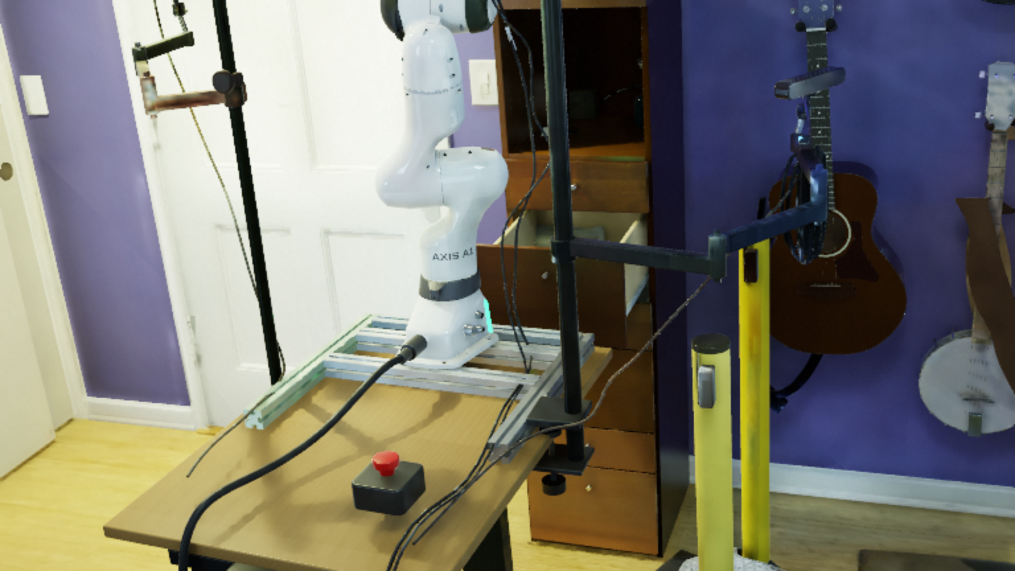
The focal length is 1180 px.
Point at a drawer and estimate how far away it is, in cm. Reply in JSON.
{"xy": [591, 180], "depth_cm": 277.4}
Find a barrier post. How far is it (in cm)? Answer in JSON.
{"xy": [759, 389], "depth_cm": 252.7}
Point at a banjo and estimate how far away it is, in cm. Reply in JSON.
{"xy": [978, 357], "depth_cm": 294.4}
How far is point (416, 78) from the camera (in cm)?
211.4
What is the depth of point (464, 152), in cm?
223.1
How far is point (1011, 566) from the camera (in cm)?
297.5
